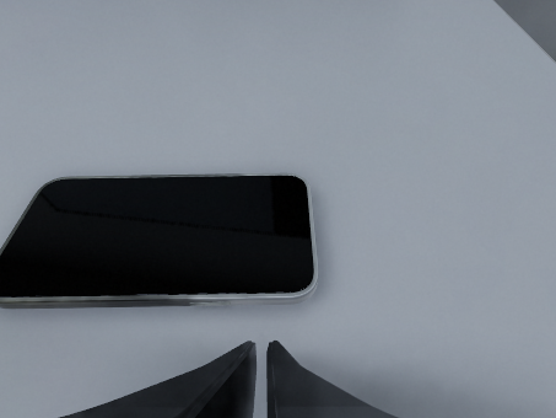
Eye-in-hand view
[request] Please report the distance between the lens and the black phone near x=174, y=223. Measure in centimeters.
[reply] 15.8 centimeters.
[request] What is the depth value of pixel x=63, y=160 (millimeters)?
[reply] 202 millimeters.
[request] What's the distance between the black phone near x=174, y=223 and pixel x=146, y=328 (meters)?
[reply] 0.050 meters.
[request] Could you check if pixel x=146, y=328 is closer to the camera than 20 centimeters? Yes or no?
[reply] Yes.
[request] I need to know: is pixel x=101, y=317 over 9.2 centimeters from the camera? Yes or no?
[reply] Yes.
